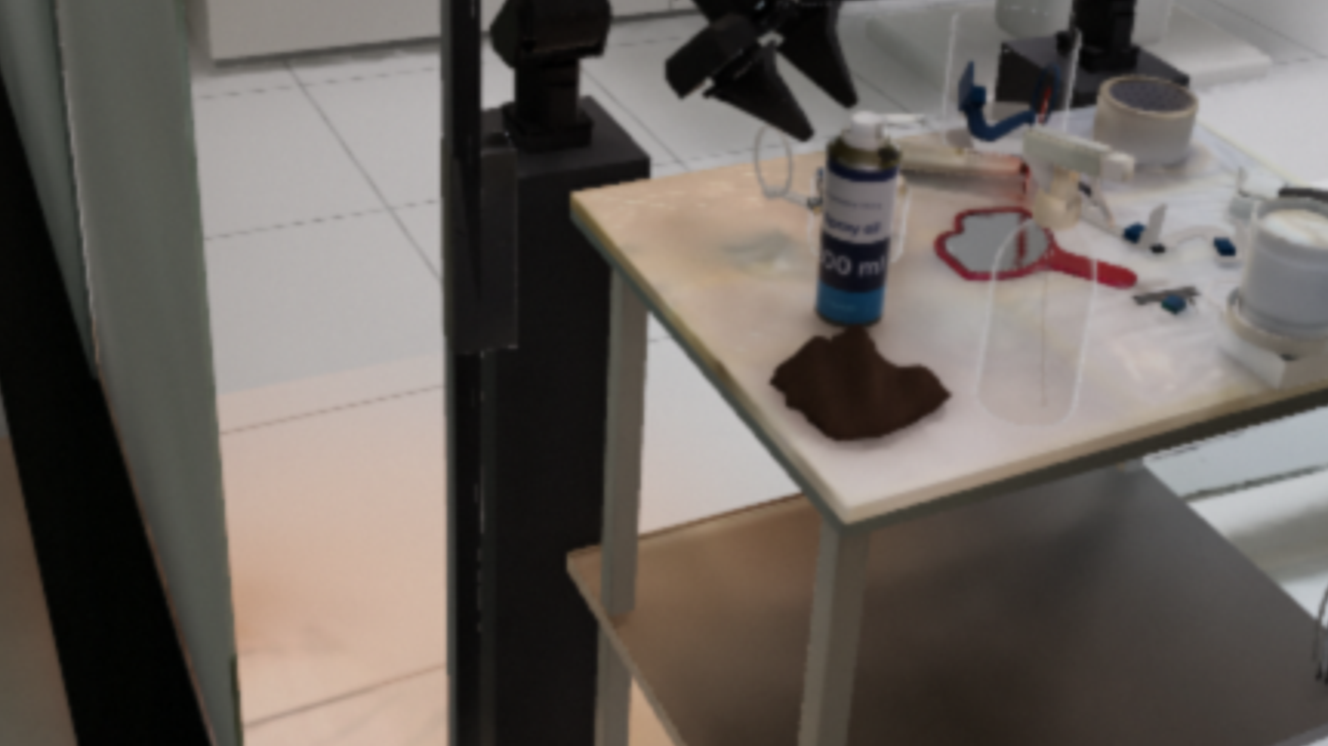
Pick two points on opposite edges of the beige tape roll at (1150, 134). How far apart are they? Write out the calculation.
Real size ≈ 8.8 cm
Opposite edges: (1097, 108), (1192, 132)
Size in pixels = √((1192 − 1097)² + (132 − 108)²) = 98 px
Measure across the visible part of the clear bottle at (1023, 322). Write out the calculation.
Real size ≈ 6.7 cm
Opposite edges: (986, 317), (1087, 332)
Size in pixels = √((1087 − 986)² + (332 − 317)²) = 102 px
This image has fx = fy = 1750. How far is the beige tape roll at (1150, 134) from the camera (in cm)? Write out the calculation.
Distance from the camera = focal length × real size ÷ size in pixels = 1750 × 8.8 ÷ 98 = 157.1 cm
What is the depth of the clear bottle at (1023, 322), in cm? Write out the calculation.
Distance from the camera = focal length × real size ÷ size in pixels = 1750 × 6.7 ÷ 102 = 115.0 cm
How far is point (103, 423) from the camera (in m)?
2.44
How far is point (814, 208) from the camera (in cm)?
135.7
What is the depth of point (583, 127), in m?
1.51
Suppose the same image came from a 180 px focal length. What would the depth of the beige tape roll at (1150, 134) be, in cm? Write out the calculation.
Distance from the camera = focal length × real size ÷ size in pixels = 180 × 8.8 ÷ 98 = 16.2 cm
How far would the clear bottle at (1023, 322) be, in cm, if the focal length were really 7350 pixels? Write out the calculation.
Distance from the camera = focal length × real size ÷ size in pixels = 7350 × 6.7 ÷ 102 = 482.8 cm
